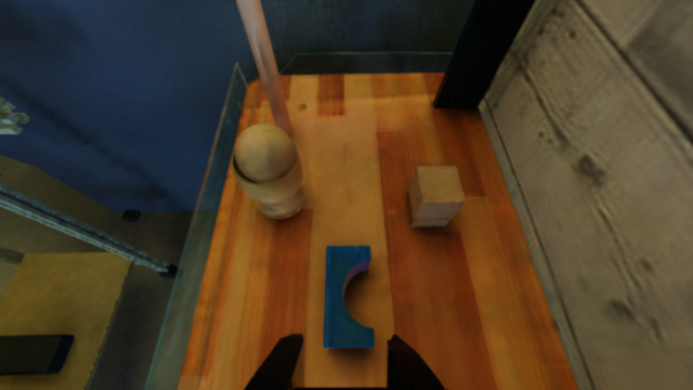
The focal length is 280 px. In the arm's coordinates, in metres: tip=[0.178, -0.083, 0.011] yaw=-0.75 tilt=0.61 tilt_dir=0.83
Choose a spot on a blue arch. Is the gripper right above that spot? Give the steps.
Blue arch: at (340, 336)
Going straight down, the gripper lands at: (346, 352)
Offset right in the image ≈ -0.003 m
Offset up in the image ≈ 0.009 m
Image right, in the arm's axes = (cos(yaw), sin(yaw)) = (cos(-0.75), sin(-0.75)) = (0.732, -0.682)
Image up, in the arm's axes = (-sin(yaw), cos(yaw)) = (0.682, 0.732)
Move = offset right * image right + offset up * image up = -0.003 * (0.732, -0.682) + 0.009 * (0.682, 0.732) = (0.004, 0.009) m
Target = tip + move = (0.178, -0.083) + (0.004, 0.009) = (0.182, -0.074) m
Length of the move = sqrt(0.004^2 + 0.009^2) = 0.010 m
Lined up (within 0.02 m)? 0.010 < 0.02, so yes
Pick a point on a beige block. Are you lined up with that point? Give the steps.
Beige block: at (445, 194)
Going straight down, the gripper lands at: (346, 352)
Offset right in the image ≈ 0.068 m
Offset up in the image ≈ 0.094 m
Image right, in the arm's axes = (cos(yaw), sin(yaw)) = (cos(-0.75), sin(-0.75)) = (0.732, -0.682)
Image up, in the arm's axes = (-sin(yaw), cos(yaw)) = (0.682, 0.732)
Move = offset right * image right + offset up * image up = 0.068 * (0.732, -0.682) + 0.094 * (0.682, 0.732) = (0.114, 0.022) m
Target = tip + move = (0.178, -0.083) + (0.114, 0.022) = (0.292, -0.061) m
Length of the move = sqrt(0.114^2 + 0.022^2) = 0.116 m
Lined up (within 0.02 m)? 0.116 >= 0.02, so no
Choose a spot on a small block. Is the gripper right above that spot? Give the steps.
Small block: at (426, 223)
Going straight down, the gripper lands at: (346, 352)
Offset right in the image ≈ 0.063 m
Offset up in the image ≈ 0.088 m
Image right, in the arm's axes = (cos(yaw), sin(yaw)) = (cos(-0.75), sin(-0.75)) = (0.732, -0.682)
Image up, in the arm's axes = (-sin(yaw), cos(yaw)) = (0.682, 0.732)
Move = offset right * image right + offset up * image up = 0.063 * (0.732, -0.682) + 0.088 * (0.682, 0.732) = (0.106, 0.021) m
Target = tip + move = (0.178, -0.083) + (0.106, 0.021) = (0.284, -0.062) m
Length of the move = sqrt(0.106^2 + 0.021^2) = 0.108 m
Lined up (within 0.02 m)? 0.108 >= 0.02, so no
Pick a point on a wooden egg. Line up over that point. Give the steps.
Wooden egg: at (252, 148)
Going straight down, the gripper lands at: (346, 352)
Offset right in the image ≈ -0.056 m
Offset up in the image ≈ 0.109 m
Image right, in the arm's axes = (cos(yaw), sin(yaw)) = (cos(-0.75), sin(-0.75)) = (0.732, -0.682)
Image up, in the arm's axes = (-sin(yaw), cos(yaw)) = (0.682, 0.732)
Move = offset right * image right + offset up * image up = -0.056 * (0.732, -0.682) + 0.109 * (0.682, 0.732) = (0.033, 0.118) m
Target = tip + move = (0.178, -0.083) + (0.033, 0.118) = (0.211, 0.035) m
Length of the move = sqrt(0.033^2 + 0.118^2) = 0.123 m
Already lined up (within 0.02 m)? 0.123 >= 0.02, so no
